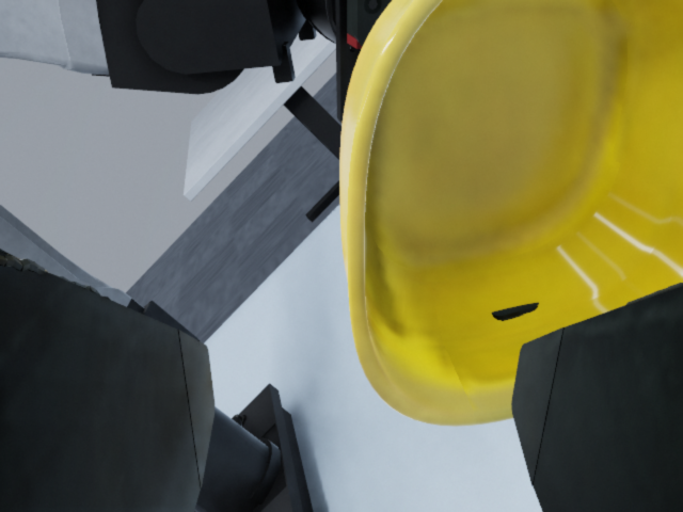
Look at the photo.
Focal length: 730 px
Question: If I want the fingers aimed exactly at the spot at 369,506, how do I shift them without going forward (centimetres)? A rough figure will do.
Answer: Right 1 cm, down 29 cm

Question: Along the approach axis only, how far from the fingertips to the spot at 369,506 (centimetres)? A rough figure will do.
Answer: 23 cm

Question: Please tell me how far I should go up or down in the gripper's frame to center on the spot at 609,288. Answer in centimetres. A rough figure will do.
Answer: Down 3 cm

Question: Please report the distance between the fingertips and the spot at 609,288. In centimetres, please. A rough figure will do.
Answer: 9 cm

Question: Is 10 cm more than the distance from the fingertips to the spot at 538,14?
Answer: Yes

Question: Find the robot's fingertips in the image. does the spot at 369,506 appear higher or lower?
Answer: Lower

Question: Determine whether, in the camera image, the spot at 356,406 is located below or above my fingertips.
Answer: Below

